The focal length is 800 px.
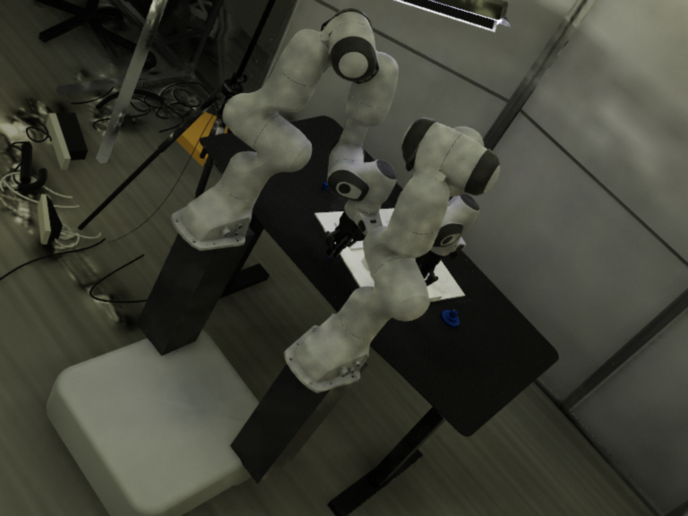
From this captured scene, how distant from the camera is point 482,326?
8.126ft

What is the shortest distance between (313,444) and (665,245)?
1.491m

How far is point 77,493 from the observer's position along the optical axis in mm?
2332

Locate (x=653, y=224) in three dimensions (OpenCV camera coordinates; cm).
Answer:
(115.4, -12.5, 298.8)

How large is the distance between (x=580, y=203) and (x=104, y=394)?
6.355ft

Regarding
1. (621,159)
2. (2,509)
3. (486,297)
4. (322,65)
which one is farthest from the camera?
(621,159)

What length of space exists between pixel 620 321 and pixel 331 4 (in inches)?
67.31

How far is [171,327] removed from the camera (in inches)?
95.74

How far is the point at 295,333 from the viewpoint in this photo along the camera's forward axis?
3.162 metres

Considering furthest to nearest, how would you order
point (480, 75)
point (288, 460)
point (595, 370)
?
point (595, 370)
point (480, 75)
point (288, 460)

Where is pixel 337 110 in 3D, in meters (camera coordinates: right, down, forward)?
(-0.029, -0.635, 3.456)

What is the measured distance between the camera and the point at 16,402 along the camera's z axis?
95.91 inches

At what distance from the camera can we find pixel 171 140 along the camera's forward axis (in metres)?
2.699

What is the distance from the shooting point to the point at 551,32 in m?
2.984

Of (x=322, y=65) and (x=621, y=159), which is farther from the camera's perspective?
(x=621, y=159)

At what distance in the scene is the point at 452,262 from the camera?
2636 millimetres

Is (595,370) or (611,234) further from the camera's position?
(595,370)

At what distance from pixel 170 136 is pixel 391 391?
1310mm

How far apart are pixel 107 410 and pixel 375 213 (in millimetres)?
951

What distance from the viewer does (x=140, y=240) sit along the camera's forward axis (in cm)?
312.3

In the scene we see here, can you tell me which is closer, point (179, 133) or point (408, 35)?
point (179, 133)

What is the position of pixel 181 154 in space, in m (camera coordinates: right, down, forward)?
(-0.729, -0.464, 3.593)

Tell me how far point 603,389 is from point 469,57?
1494mm
